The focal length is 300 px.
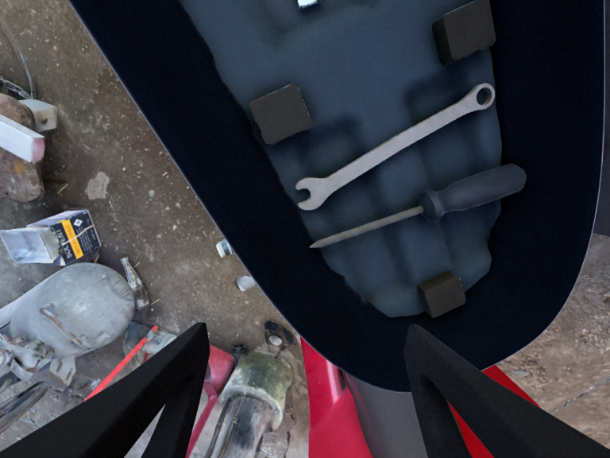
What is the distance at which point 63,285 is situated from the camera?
1.00m

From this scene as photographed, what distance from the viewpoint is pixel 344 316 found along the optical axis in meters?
0.22

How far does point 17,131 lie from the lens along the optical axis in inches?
34.29

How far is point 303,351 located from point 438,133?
0.68m

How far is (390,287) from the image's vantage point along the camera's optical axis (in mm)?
241

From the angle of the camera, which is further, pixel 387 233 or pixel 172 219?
pixel 172 219

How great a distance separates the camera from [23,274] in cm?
143.9

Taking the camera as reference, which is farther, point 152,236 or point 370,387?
point 152,236

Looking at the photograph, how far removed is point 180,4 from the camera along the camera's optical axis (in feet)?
0.53

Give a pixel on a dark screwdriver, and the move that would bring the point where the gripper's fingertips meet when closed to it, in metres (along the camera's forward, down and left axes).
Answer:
(491, 181), offset (0.091, -0.068, -0.120)

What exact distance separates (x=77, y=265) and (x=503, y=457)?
1334mm

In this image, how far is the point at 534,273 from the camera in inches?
8.87

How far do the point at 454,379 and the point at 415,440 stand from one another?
0.52 m

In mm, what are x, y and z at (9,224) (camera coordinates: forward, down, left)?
(1321, -19, 1285)

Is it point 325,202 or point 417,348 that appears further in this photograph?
point 325,202

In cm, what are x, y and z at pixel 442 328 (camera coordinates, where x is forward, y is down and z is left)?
(23.8, 7.8, -10.7)

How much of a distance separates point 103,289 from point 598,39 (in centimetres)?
131.2

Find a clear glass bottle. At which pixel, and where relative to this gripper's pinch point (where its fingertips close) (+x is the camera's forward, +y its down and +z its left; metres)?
[137,287], offset (1.145, 0.202, 0.689)

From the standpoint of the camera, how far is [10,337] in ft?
3.30

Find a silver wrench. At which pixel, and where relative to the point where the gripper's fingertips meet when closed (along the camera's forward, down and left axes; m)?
(330, 184), offset (0.092, -0.066, -0.015)

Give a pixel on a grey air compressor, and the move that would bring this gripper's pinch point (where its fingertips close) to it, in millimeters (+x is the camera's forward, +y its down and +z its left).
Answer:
(55,328), offset (842, 273, 777)
